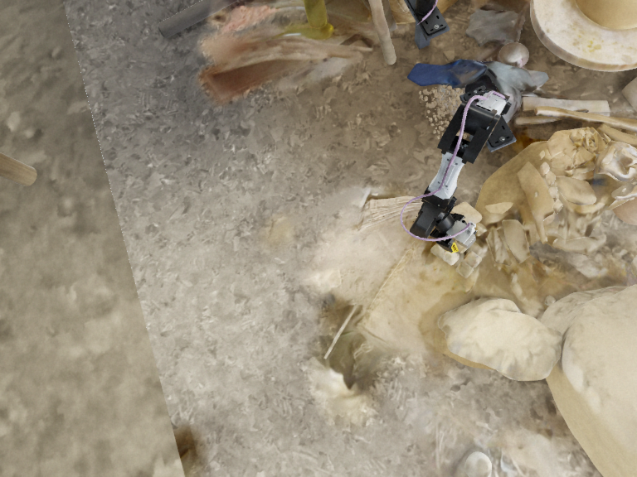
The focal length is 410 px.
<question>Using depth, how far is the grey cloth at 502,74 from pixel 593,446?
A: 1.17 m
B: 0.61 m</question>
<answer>A</answer>
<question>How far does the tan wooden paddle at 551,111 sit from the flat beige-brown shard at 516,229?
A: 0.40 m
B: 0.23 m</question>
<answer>A</answer>
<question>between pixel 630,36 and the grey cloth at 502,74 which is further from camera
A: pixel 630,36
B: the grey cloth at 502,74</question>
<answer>B</answer>
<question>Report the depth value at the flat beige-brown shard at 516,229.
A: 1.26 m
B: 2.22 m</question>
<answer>A</answer>
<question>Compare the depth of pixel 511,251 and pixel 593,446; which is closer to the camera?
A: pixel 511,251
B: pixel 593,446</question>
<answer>B</answer>
